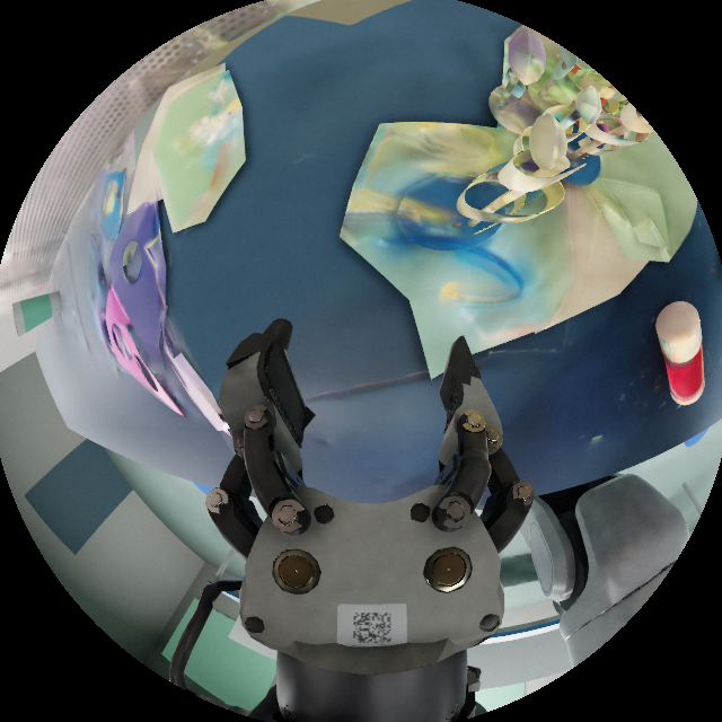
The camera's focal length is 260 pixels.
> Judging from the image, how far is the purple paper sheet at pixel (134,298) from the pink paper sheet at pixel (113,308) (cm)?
Measured in 3D, the distance from the purple paper sheet at pixel (134,298) to the pink paper sheet at pixel (113,308) is 7.4 centimeters.
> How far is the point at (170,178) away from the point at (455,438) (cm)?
The distance from the point at (170,178) to the point at (455,438) is 31.1 centimeters.
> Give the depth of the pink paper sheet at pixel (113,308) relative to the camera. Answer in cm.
Looking through the camera, the pink paper sheet at pixel (113,308) is about 24.1 centimeters away.
